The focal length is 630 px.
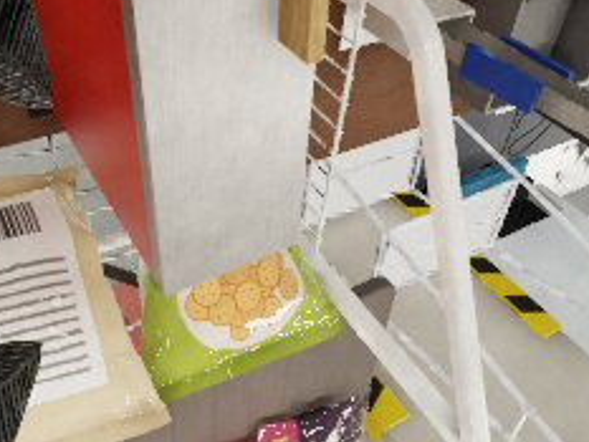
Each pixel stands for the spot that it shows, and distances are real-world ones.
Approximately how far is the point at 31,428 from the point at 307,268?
0.24m

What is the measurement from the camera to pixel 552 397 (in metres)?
1.74

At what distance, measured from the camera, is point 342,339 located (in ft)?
4.25

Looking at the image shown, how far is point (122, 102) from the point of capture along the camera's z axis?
25.6 centimetres

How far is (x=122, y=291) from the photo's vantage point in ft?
6.29

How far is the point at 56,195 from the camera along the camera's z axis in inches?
17.04

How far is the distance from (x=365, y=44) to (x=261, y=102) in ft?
0.99

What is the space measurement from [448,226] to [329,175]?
136 millimetres

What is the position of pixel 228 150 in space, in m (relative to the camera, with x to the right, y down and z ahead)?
(-0.028, -0.030, 0.268)

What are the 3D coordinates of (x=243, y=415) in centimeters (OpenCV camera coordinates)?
(-10.1, 38.6, 126.7)

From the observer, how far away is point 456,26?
1.617 feet

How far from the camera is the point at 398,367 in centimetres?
48.4

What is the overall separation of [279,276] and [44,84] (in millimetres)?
328

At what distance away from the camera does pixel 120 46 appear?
0.764 feet

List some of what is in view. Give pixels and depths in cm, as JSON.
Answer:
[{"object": "white metal rack", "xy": [476, 213], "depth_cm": 182.1}, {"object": "tall red box", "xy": [200, 157], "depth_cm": 26.2}]
